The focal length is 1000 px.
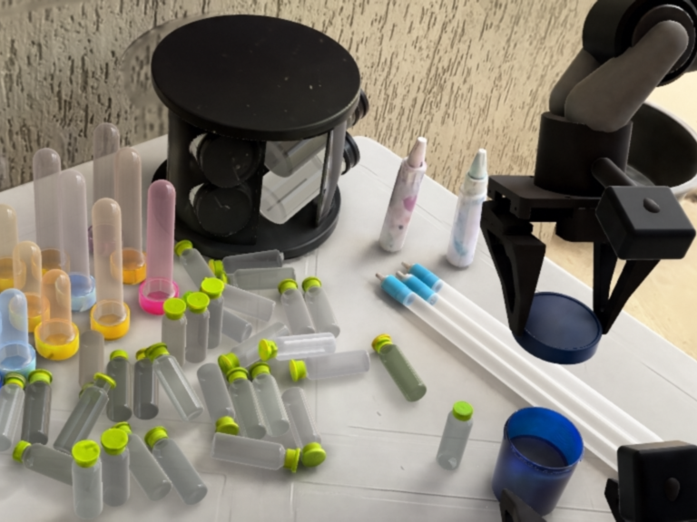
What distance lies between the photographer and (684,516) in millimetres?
550

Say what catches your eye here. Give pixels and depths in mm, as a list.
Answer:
- vial (279, 427): 740 mm

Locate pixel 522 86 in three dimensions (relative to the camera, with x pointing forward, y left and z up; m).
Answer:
(1.553, -0.270, 0.271)

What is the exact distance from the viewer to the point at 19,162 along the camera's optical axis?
3.193 feet

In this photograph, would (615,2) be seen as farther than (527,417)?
No

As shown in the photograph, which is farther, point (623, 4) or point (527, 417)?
point (527, 417)

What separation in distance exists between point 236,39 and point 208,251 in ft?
0.633

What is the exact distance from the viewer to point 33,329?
0.792 meters

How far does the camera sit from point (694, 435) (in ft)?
2.654

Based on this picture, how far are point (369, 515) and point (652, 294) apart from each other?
148.7 cm

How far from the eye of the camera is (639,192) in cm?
57.0

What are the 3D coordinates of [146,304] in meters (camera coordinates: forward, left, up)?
(0.825, 0.168, -0.037)

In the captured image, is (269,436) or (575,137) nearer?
(575,137)

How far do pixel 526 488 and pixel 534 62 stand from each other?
0.968 metres

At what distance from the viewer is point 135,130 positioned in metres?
1.054

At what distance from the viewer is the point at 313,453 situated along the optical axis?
719 mm

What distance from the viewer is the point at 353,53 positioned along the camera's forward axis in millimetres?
1226

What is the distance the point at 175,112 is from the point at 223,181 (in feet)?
0.226
